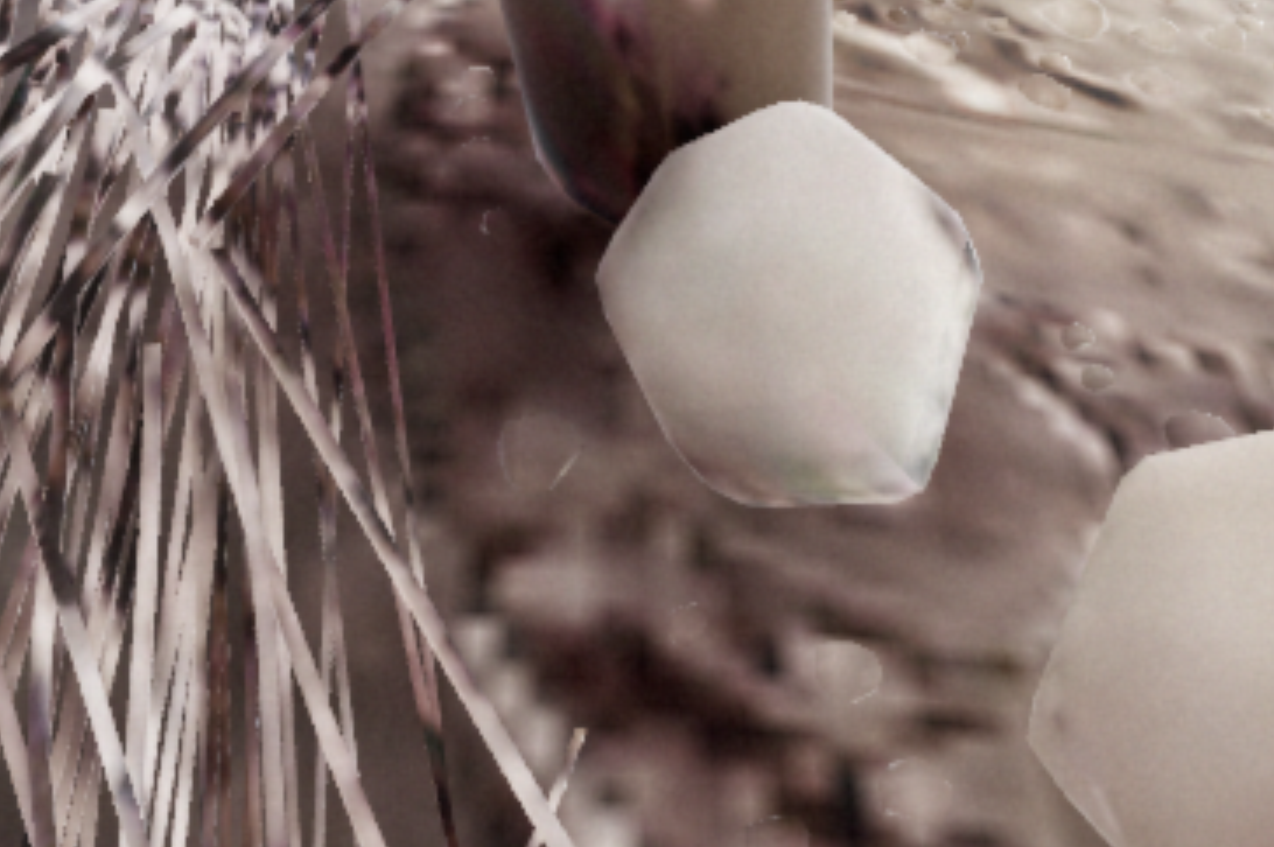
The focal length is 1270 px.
Tell me how far into the scene the loose round stone at (824,302) sits, measured from the camera.
(A) 112 mm
(B) 194 mm
B
Could a parallel gripper set to 30 mm close around the loose round stone at (824,302)?
(A) Yes
(B) No
B
